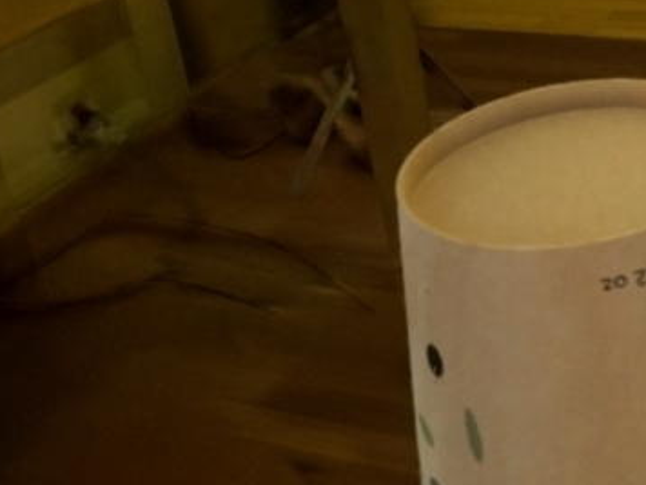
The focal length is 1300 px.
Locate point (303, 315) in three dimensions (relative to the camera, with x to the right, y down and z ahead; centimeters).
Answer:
(-2.4, 10.1, 184.8)

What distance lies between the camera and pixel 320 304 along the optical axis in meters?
1.866

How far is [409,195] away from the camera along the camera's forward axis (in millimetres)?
208

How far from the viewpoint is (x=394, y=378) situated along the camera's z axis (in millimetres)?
1670

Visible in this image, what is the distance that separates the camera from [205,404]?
1.703m

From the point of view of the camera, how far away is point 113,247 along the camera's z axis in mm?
2137

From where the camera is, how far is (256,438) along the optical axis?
1617mm

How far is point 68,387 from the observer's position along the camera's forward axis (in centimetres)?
180.0

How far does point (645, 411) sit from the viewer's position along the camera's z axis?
0.603ft

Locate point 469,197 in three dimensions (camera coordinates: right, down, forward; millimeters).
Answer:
(23, -7, 205)

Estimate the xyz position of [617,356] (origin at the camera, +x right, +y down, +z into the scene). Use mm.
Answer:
(41, 16, 181)

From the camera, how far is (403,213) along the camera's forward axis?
196 millimetres

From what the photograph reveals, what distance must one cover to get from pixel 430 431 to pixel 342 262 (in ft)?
5.744
